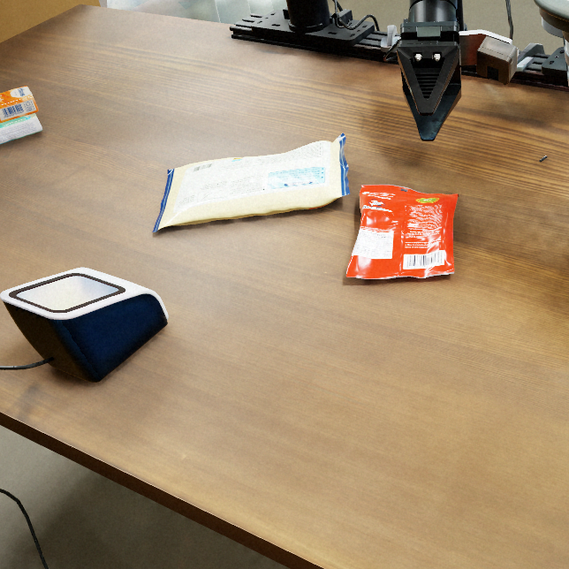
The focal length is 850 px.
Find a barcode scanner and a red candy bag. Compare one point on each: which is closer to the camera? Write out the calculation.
Barcode scanner: at (68, 320), depth ≈ 72.0 cm
Red candy bag: at (391, 250), depth ≈ 86.4 cm
Depths: 72.0 < 86.4
Answer: barcode scanner
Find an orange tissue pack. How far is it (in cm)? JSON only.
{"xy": [7, 102], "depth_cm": 116.1}
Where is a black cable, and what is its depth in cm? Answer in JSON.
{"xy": [28, 520], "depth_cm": 95.7}
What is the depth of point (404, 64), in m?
0.940
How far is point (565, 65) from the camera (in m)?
1.123
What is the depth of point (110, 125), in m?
1.196
